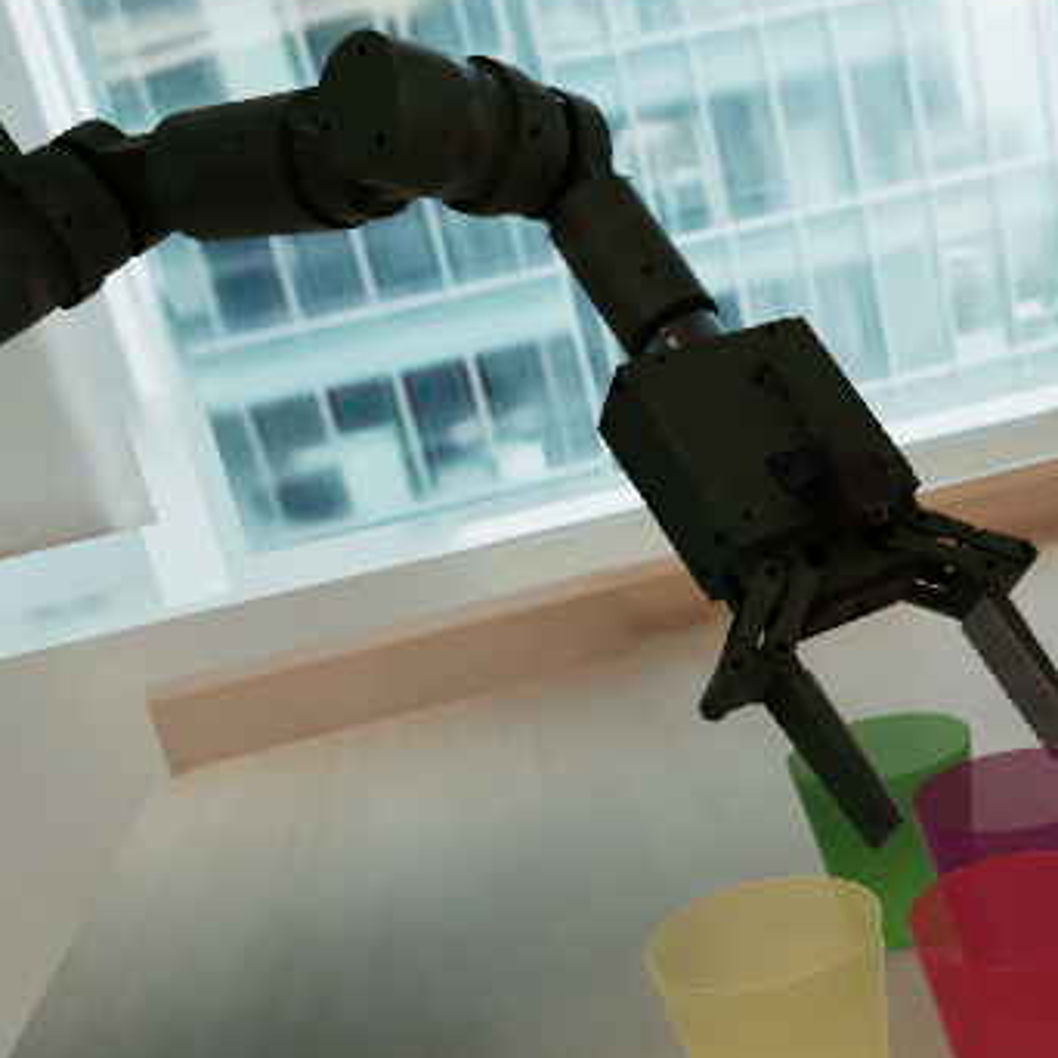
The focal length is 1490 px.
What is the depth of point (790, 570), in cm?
56.8
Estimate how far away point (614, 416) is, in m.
0.60
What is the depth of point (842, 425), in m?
0.60
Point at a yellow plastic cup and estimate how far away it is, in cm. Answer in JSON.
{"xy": [815, 1034], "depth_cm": 45.0}
